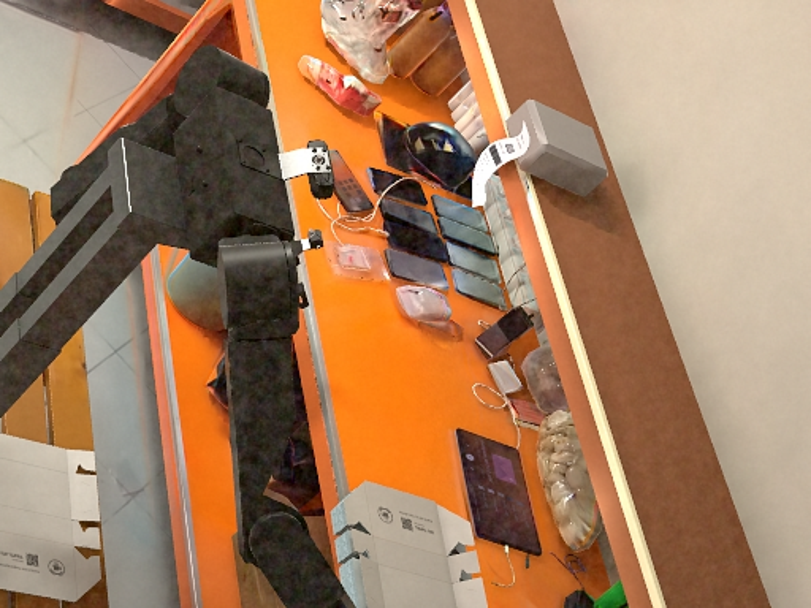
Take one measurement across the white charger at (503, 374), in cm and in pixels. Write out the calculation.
True size: about 7.5 cm
Edges: (496, 362), (513, 392)
Size in pixels = sqrt((513 - 496)^2 + (392 - 362)^2) = 34 px
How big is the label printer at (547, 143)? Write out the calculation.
True size: about 23.3 cm
Edges: (507, 125), (608, 172)
Size in pixels = sqrt((608 - 507)^2 + (172 - 125)^2) = 111 px
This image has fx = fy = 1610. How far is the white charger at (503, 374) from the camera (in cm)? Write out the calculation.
Distance = focal length * true size / size in pixels = 1610 * 7.5 / 34 = 355.1 cm
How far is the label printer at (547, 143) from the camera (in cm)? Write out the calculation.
Distance = focal length * true size / size in pixels = 1610 * 23.3 / 111 = 338.0 cm
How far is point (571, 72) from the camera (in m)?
3.762
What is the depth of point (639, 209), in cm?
350.7
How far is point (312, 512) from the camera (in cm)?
384.7
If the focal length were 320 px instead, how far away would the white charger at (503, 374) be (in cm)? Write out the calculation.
Distance = focal length * true size / size in pixels = 320 * 7.5 / 34 = 70.6 cm
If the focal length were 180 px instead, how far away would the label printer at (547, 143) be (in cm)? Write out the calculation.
Distance = focal length * true size / size in pixels = 180 * 23.3 / 111 = 37.8 cm
